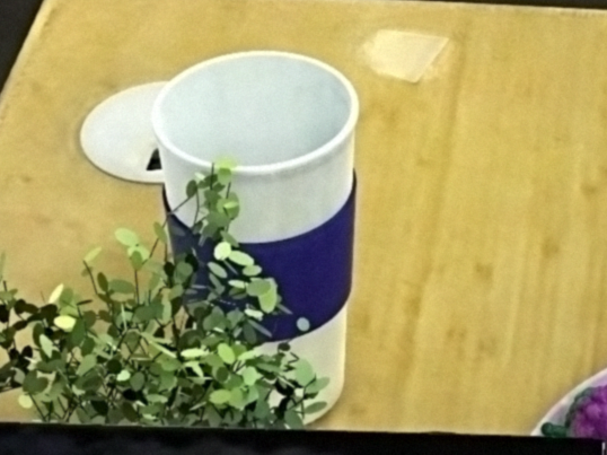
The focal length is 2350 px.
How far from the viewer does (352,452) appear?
65.5cm

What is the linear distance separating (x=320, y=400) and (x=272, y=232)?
11.3 centimetres

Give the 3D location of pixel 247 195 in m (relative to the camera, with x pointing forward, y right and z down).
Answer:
(0.985, -0.023, -0.013)

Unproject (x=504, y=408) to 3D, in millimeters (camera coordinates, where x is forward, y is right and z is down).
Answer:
(1089, 93, 83)

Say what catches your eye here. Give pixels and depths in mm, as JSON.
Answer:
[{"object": "green plant", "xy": [134, 383], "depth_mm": 826}]

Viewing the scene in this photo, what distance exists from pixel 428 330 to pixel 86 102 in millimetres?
271

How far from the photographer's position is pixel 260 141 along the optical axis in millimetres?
1068

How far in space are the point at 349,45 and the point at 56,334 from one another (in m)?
0.477

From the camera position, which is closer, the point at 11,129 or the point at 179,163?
the point at 179,163

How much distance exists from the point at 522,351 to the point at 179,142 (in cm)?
20.1

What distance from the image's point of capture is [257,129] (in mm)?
1064

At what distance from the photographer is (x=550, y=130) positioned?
4.130 ft

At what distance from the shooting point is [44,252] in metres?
1.194

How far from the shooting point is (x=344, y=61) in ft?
4.326

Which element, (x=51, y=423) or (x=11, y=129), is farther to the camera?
(x=11, y=129)

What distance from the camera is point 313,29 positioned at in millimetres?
1345

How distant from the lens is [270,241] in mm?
1002

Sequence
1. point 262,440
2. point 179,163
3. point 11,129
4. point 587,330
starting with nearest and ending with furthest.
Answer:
point 262,440, point 179,163, point 587,330, point 11,129
